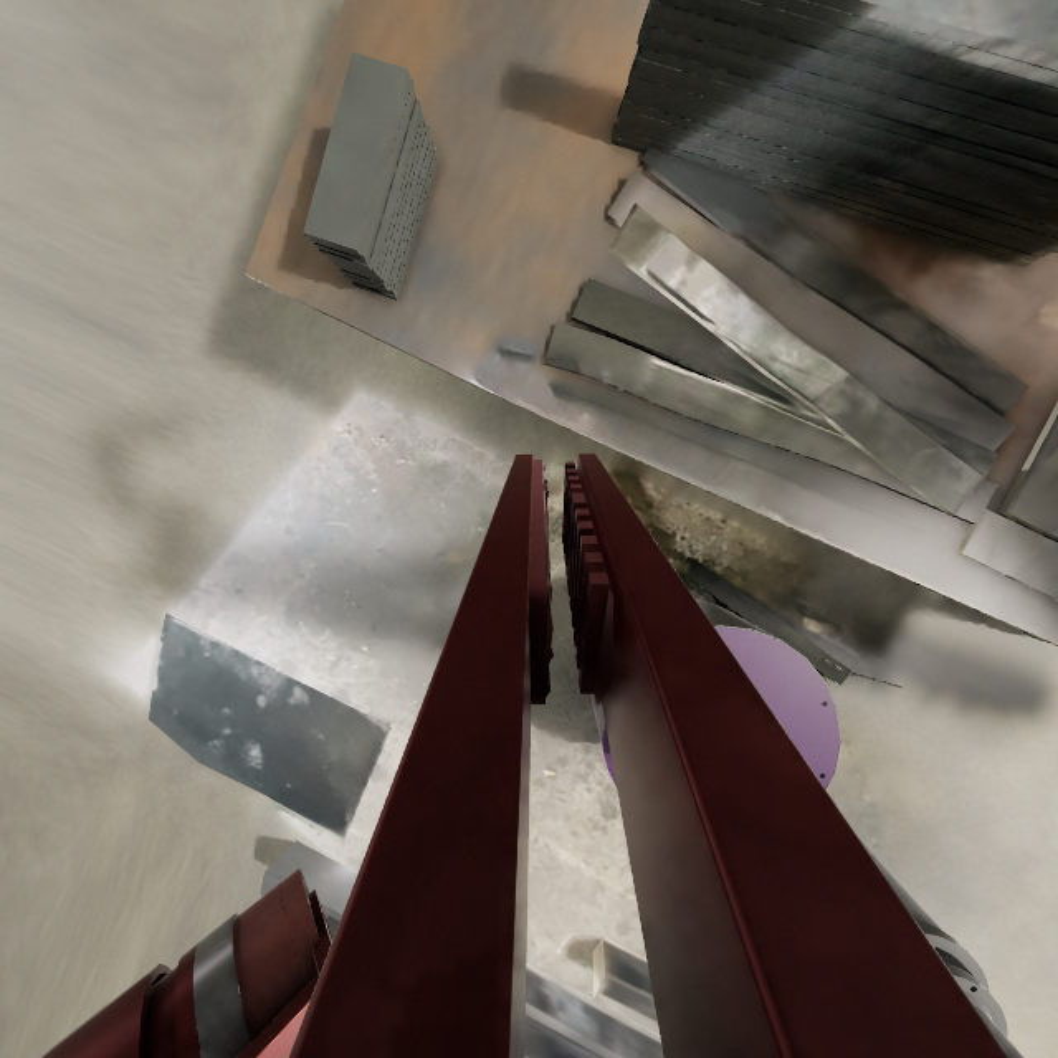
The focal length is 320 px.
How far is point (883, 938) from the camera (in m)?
0.014
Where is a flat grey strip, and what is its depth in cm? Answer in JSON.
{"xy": [633, 324], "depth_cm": 38.0}
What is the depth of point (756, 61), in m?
0.284
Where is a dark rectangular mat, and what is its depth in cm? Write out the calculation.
Location: (247, 738)
Opposite edges: (153, 674), (367, 783)
Span in pixels = √((367 - 153)² + (783 - 674)²) = 240 px
Actual span ≈ 90.1 cm
Distance = focal length · actual span / span in pixels = 320 · 90.1 / 240 = 120.1 cm
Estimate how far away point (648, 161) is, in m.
0.371
